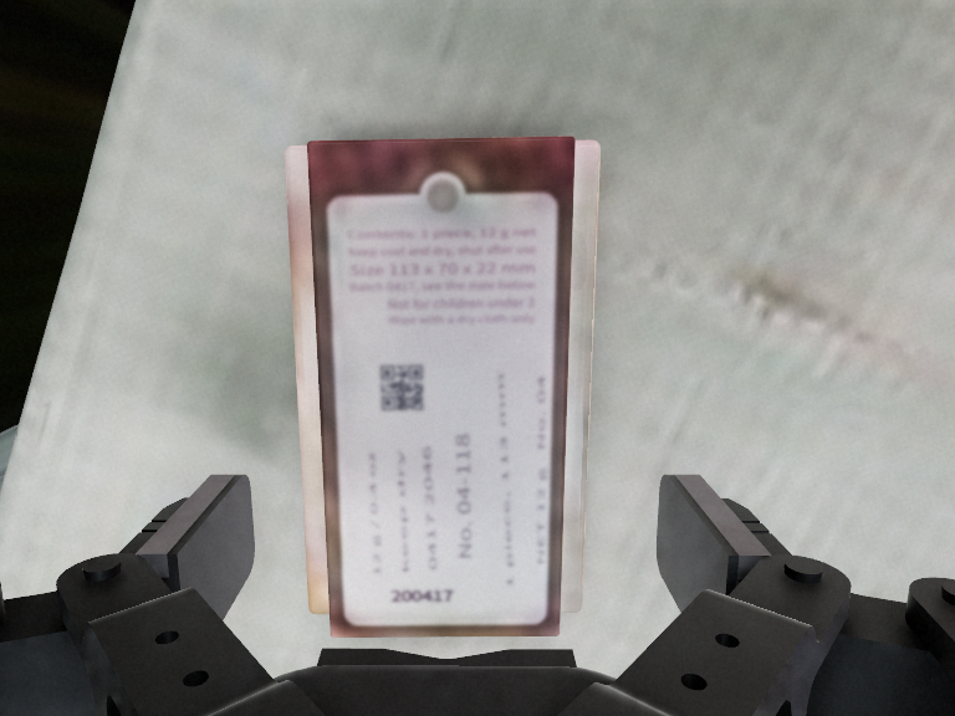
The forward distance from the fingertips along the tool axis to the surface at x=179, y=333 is 2.6cm.
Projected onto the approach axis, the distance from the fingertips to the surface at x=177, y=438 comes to 2.6cm.
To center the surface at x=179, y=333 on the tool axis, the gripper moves 6.8cm to the left and 3.3cm up.
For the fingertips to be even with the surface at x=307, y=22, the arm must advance 2.6cm.
